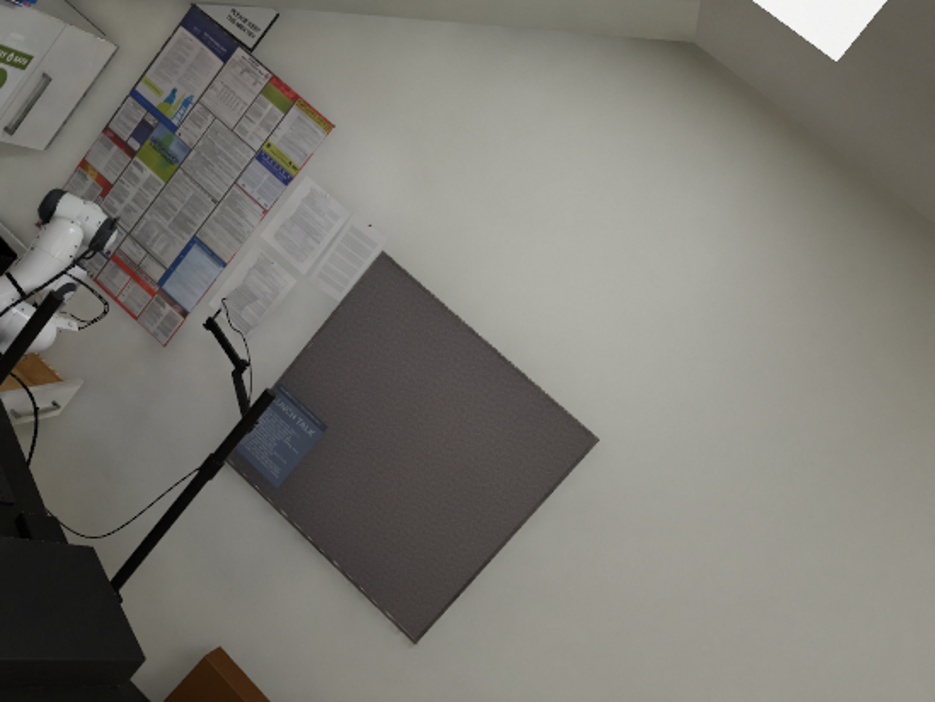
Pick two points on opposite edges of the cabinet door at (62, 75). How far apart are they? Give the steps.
True size: about 45.8 cm
Edges: (15, 144), (91, 34)
Size in pixels = sqrt((91 - 15)^2 + (144 - 34)^2) = 134 px
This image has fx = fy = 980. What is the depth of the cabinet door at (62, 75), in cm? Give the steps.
Distance = focal length * true size / size in pixels = 980 * 45.8 / 134 = 335.0 cm
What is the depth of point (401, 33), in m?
3.17
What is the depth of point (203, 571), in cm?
336.9
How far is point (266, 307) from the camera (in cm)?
329.4
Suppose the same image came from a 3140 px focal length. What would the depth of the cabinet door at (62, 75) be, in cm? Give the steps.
Distance = focal length * true size / size in pixels = 3140 * 45.8 / 134 = 1073.2 cm
